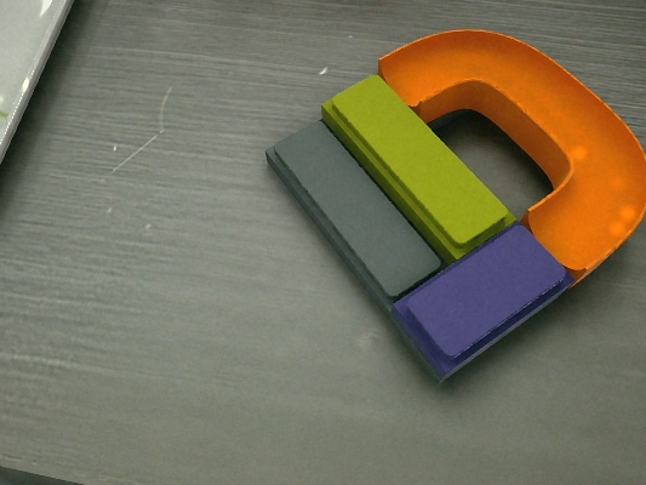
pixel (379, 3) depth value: 307 millimetres
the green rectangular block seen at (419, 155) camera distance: 232 millimetres
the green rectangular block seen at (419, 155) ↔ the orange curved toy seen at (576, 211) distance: 67 millimetres
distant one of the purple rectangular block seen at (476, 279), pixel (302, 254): pixel (302, 254)
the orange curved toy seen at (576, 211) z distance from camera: 224 millimetres
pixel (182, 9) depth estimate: 310 millimetres
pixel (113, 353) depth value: 223 millimetres
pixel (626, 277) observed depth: 232 millimetres
